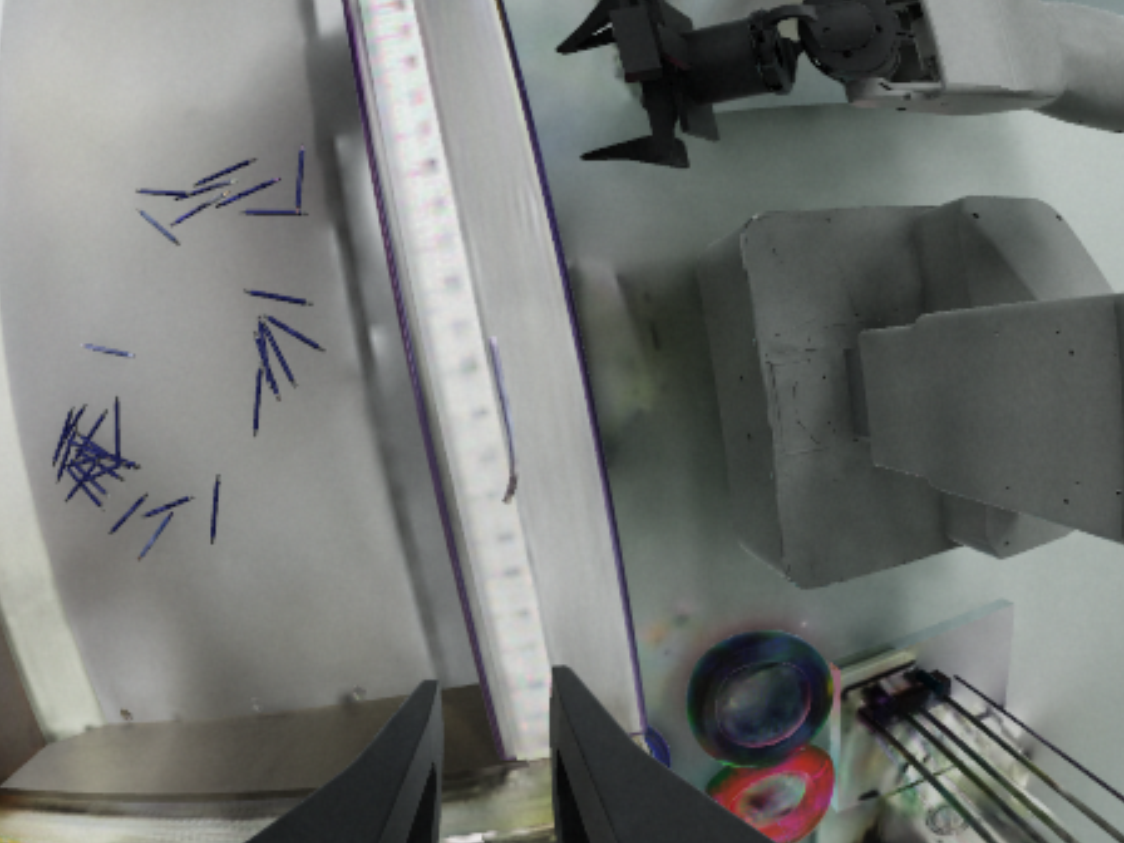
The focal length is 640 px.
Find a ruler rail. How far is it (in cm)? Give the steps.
Pixel: (462, 277)
Endpoints: (399, 322), (571, 287)
Span in the image = √((571 − 399)² + (322 − 287)²) = 176 px
True span ≈ 4.1 cm
Depth = focal length × true span ÷ span in the image = 640 × 4.1 ÷ 176 = 14.9 cm
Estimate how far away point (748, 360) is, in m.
0.778
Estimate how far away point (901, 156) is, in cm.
93.1
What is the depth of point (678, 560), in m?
1.029
